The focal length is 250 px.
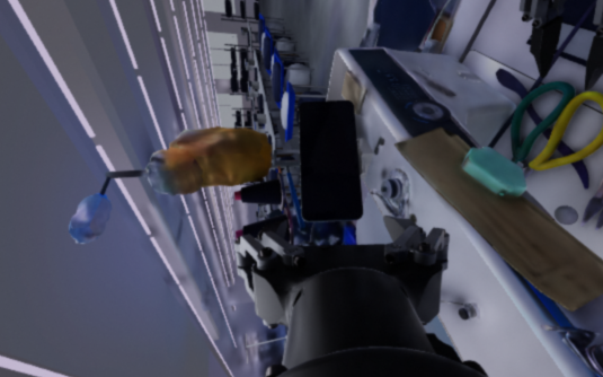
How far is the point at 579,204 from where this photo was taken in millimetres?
270

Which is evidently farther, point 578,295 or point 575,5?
point 575,5

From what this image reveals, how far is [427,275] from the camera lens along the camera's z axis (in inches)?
4.16

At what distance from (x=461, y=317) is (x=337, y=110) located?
0.261 metres

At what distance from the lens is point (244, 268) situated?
0.530 ft

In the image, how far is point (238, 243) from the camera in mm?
159

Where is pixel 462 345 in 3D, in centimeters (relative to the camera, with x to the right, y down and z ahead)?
(13.2, 12.7, 18.9)

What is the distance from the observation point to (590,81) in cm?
22.1

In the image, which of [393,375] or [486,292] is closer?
[393,375]

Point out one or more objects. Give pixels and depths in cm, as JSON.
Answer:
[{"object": "dark rectangular slab", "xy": [318, 129], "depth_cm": 32.1}, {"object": "mint green block", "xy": [484, 171], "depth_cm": 19.9}, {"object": "dark purple strip", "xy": [504, 79], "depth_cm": 34.5}]

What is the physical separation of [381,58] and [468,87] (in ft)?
0.445

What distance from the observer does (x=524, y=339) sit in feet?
0.468

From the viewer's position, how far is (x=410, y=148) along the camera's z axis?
0.770 feet

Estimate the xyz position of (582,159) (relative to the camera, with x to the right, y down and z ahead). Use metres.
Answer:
(0.329, -0.033, 0.266)

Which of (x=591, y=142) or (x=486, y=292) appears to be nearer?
(x=486, y=292)

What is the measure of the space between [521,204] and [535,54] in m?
0.187

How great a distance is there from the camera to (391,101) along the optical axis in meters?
0.296

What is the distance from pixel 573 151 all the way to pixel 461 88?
153 millimetres
